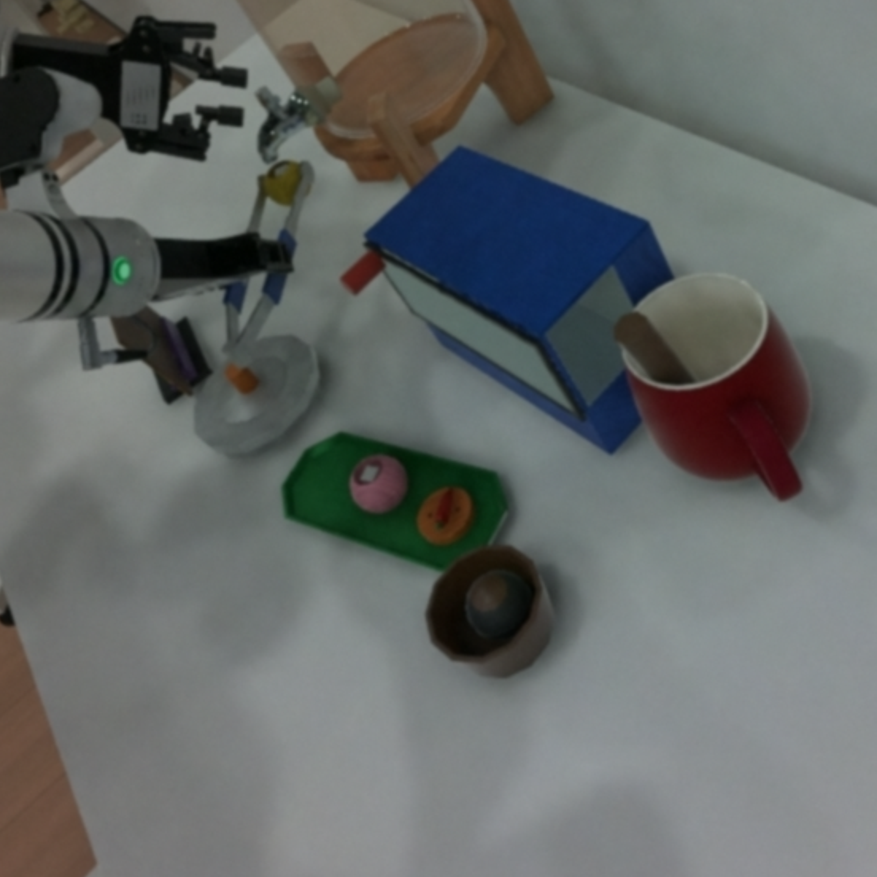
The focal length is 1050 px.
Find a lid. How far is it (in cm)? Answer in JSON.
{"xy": [254, 391], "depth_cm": 76.4}
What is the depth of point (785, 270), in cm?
66.4
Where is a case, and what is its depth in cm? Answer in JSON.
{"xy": [477, 285], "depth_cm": 59.7}
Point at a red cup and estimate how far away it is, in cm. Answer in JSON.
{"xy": [768, 410], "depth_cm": 53.4}
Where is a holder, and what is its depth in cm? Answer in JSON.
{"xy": [180, 345], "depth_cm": 86.5}
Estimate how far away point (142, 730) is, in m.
0.64
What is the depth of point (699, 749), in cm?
49.0
